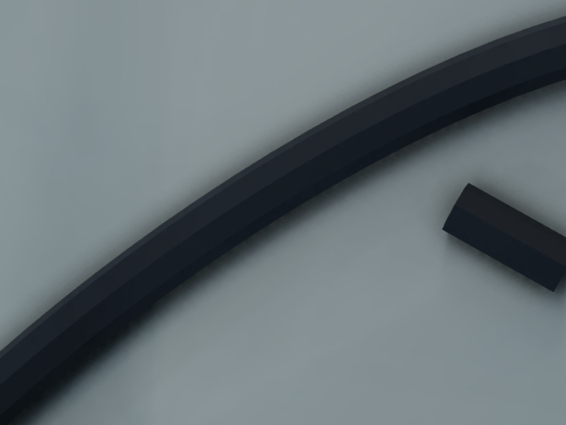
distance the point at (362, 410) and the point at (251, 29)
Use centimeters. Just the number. 6.0
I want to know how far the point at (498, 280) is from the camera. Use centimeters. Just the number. 32.4
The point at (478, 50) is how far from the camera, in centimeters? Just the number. 31.5
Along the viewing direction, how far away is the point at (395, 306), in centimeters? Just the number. 32.5
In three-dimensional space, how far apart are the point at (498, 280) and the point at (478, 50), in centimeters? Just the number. 3.5
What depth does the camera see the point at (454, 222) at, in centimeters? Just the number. 31.7
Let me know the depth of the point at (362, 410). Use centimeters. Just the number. 32.5
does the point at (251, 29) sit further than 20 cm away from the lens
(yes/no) yes
